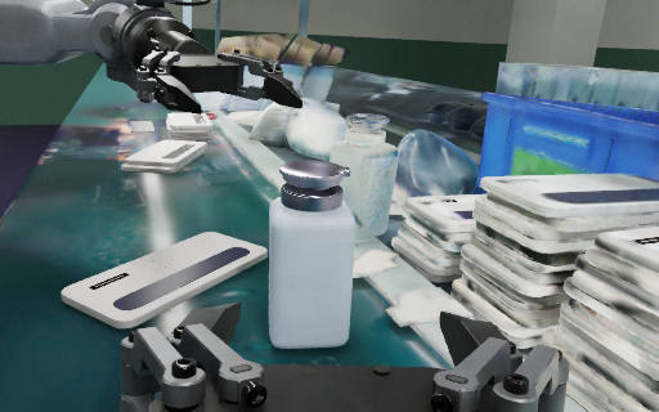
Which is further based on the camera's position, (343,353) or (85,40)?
(85,40)

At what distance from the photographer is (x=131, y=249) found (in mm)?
472

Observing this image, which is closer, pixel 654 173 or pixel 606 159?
pixel 654 173

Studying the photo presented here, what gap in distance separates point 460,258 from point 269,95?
224mm

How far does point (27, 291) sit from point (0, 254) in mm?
89

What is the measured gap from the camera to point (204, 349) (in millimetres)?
134

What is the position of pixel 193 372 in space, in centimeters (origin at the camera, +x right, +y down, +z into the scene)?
(-3.1, 3.8, 11.5)

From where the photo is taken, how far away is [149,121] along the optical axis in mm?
1132

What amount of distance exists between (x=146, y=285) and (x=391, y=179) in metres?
0.245

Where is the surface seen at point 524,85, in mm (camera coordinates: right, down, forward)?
(653, -403, 1680)

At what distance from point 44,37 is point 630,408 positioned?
0.633m

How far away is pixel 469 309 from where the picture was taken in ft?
1.245

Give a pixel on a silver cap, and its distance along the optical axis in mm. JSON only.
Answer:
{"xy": [308, 191], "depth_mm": 310}

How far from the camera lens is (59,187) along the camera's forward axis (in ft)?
2.115

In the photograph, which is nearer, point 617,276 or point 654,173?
point 617,276

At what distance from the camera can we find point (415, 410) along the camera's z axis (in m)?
0.117

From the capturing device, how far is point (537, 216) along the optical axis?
1.104 ft

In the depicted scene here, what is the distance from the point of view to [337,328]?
328 millimetres
